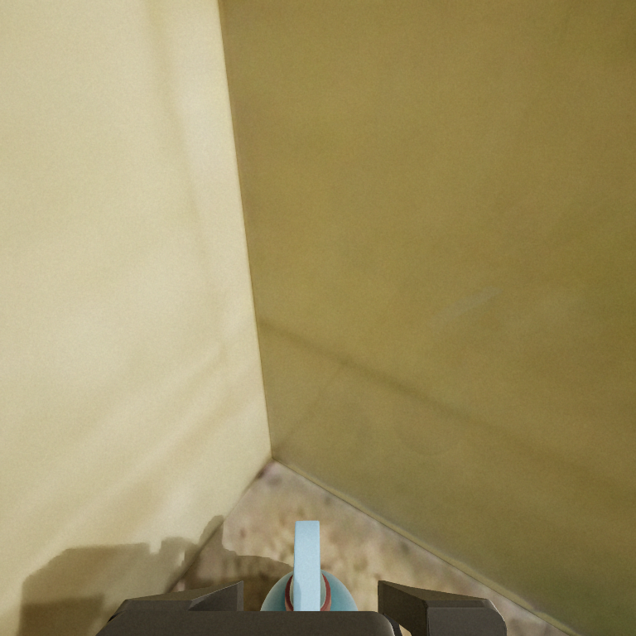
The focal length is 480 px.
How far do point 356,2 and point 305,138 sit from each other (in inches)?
2.69

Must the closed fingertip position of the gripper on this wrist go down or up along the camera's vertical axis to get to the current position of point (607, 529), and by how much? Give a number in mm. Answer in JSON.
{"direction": "down", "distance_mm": 24}

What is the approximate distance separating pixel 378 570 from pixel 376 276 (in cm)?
31.3

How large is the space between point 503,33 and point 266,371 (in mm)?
310

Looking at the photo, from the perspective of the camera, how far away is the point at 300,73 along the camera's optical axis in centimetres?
22.7

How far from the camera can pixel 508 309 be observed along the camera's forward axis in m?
0.244

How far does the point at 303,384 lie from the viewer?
0.399 metres

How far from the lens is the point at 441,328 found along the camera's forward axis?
0.908ft

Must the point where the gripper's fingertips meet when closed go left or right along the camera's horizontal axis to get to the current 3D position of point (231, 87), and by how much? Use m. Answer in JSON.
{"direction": "left", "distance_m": 0.043}

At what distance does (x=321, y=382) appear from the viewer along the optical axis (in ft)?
1.251

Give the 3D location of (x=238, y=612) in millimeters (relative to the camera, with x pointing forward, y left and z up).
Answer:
(117, 20, -73)

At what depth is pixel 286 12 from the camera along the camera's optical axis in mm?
213

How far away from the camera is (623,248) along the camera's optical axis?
196mm

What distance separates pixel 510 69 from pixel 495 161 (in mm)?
36

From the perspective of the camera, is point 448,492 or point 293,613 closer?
point 293,613

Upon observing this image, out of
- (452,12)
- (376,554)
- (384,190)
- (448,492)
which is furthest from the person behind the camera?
(376,554)

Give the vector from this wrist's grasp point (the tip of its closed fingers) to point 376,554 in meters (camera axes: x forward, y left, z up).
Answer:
(0.269, -0.059, -0.116)

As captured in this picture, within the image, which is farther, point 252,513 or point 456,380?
point 252,513

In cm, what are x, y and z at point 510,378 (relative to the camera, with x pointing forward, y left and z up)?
(27.1, -11.0, -3.4)

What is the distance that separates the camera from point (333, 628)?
11.2 cm

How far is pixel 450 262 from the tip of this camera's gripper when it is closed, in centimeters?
16.7

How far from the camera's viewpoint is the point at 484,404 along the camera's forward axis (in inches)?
11.64

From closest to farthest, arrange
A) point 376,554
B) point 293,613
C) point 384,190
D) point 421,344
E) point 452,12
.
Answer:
point 293,613, point 452,12, point 384,190, point 421,344, point 376,554

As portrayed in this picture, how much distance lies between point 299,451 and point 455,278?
294mm

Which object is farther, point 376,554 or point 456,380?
point 376,554

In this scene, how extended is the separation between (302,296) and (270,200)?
0.232 feet

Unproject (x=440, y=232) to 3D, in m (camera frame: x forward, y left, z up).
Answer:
(0.239, -0.061, 0.043)
